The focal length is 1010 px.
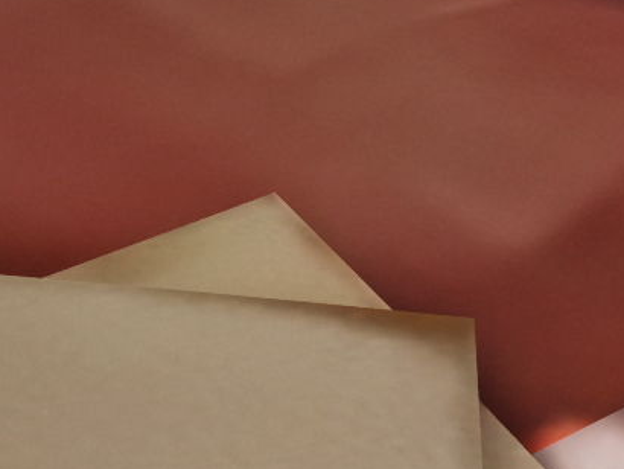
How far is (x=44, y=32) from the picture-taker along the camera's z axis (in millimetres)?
164

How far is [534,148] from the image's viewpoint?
142 mm

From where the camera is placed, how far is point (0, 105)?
0.477ft

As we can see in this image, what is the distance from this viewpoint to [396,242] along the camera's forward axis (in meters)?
0.12

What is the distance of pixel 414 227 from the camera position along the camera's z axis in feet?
0.41

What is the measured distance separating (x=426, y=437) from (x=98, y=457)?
0.03 meters

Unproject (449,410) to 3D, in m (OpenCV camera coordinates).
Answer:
(0.012, 0.015, 0.086)

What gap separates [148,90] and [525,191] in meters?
0.06

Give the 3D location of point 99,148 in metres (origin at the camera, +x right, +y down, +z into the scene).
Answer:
(-0.026, -0.011, 0.138)

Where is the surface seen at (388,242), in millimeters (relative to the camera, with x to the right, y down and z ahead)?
(9, 1, 123)

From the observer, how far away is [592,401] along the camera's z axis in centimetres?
10.1

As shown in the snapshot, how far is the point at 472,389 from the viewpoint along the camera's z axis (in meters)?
0.09

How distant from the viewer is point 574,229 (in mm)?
126

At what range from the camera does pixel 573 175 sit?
137 mm
